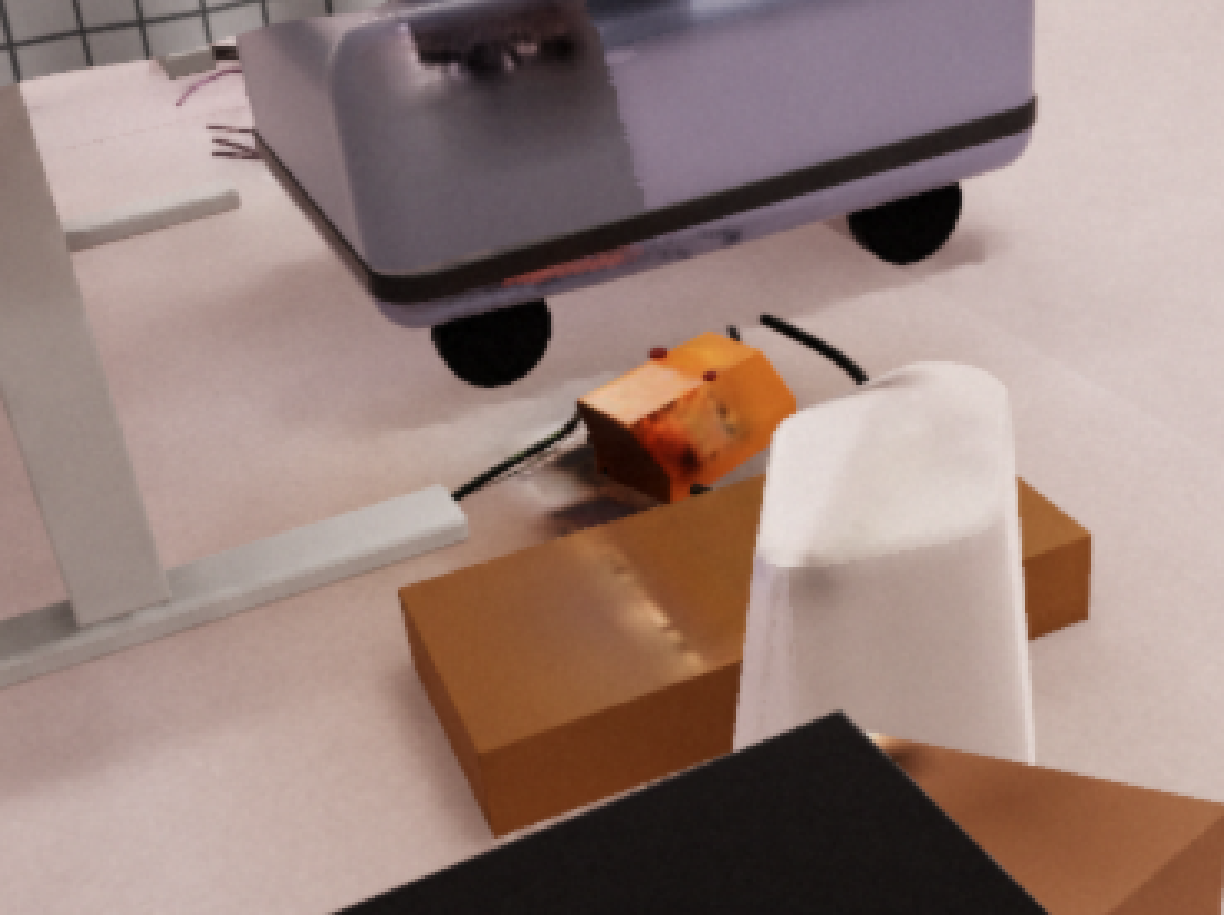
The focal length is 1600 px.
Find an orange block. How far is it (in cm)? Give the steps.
Position in the image: (681, 442)
Opposite edges: (597, 472), (768, 358)
Size in pixels = sqrt((768 - 597)^2 + (472 - 358)^2) = 206 px
Physical size: about 18.8 cm
Depth = focal length * physical size / size in pixels = 1600 * 18.8 / 206 = 146.0 cm
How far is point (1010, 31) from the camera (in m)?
1.576
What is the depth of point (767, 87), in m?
1.518
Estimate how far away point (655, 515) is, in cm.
124.7
